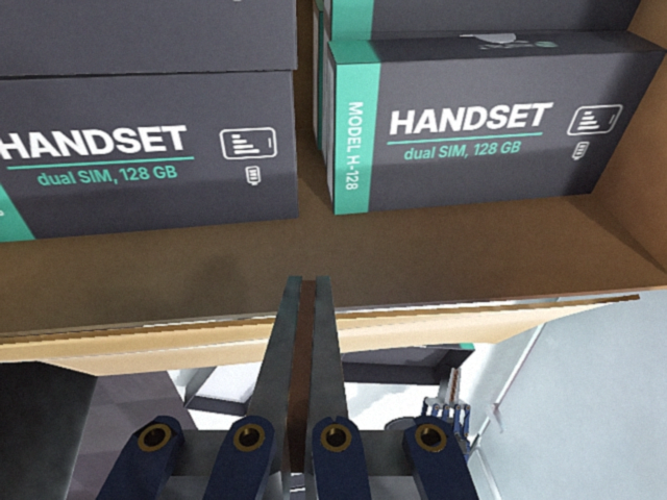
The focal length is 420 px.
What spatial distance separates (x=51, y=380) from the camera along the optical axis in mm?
570

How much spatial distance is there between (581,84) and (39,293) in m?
0.35

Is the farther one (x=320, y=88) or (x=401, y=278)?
(x=320, y=88)

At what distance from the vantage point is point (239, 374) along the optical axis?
640 mm

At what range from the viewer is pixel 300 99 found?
0.36m

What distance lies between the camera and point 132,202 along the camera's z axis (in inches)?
10.59

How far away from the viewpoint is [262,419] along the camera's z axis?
85mm

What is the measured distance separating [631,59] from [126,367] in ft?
1.50

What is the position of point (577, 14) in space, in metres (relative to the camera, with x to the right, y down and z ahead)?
(0.155, -0.150, 0.267)

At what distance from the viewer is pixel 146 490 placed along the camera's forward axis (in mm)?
75

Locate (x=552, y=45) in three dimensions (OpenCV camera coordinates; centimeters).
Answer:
(13.2, -12.3, 25.2)

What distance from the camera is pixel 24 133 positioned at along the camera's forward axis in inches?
9.03

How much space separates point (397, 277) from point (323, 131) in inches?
5.39

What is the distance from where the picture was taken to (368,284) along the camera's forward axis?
0.831 ft

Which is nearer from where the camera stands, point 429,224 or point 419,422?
point 419,422

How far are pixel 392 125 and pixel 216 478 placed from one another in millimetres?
224
